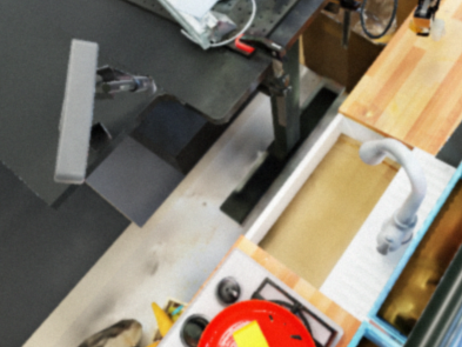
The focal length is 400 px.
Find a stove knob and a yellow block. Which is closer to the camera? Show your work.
Stove knob: pixel (231, 287), depth ≈ 66.8 cm
Yellow block: pixel (249, 345), depth ≈ 59.1 cm
Comparison: 59.1 < 66.8
Closer to the camera: yellow block
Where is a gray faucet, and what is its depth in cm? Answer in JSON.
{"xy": [374, 148], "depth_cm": 58.3}
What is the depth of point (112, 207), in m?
1.448
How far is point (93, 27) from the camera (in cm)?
87.9
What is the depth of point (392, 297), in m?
0.524
